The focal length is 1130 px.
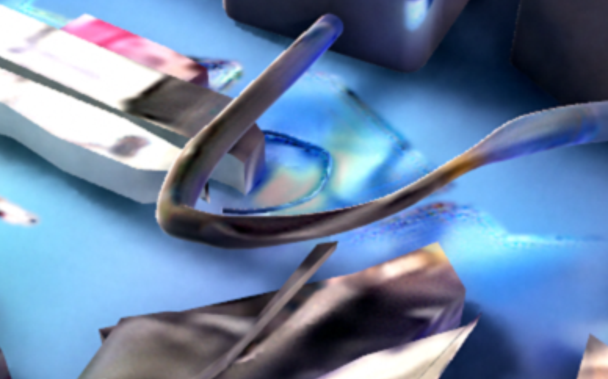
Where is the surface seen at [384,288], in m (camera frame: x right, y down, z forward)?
(0.016, 0.020, 0.223)

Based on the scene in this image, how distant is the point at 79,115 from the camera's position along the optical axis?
25.1cm

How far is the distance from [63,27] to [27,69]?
0.023 meters

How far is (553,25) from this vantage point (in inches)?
10.46

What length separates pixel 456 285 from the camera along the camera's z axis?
0.224 meters

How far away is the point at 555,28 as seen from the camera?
0.266m

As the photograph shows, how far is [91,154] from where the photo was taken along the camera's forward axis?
24.4cm

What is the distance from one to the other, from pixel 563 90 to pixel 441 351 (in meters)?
0.099

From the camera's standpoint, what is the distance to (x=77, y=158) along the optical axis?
24.8 cm

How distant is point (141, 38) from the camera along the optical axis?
0.285 m

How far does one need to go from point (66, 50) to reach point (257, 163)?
2.28 inches

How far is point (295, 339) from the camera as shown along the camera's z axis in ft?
0.705

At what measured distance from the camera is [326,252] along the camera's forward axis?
0.713 feet

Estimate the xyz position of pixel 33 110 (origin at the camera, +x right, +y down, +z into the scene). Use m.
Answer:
(-0.061, -0.018, 0.253)

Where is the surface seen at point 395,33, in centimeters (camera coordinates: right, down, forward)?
(2.2, -3.8, 27.5)
